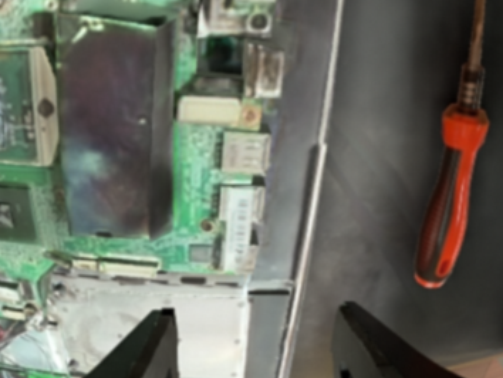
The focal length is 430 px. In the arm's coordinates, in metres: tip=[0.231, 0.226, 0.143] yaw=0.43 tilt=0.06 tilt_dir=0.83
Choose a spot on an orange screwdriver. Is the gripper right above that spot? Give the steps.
Orange screwdriver: at (471, 131)
Spot straight below the gripper: (240, 215)
Offset right in the picture ~ 0.085 m
Offset up in the picture ~ 0.026 m
Picture right, in the arm's axes = (cos(yaw), sin(yaw)) = (cos(0.43), sin(0.43)) = (0.909, 0.417)
Picture up, in the arm's axes = (-sin(yaw), cos(yaw)) = (-0.417, 0.909)
Move = offset right * picture right + offset up * picture up = 0.085 * (0.909, 0.417) + 0.026 * (-0.417, 0.909) = (0.066, 0.059) m
Target = tip + move = (0.231, 0.226) + (0.066, 0.059) = (0.297, 0.285) m
Length of the move = sqrt(0.066**2 + 0.059**2) = 0.089 m
Lined up (within 0.02 m)? 0.089 >= 0.02, so no
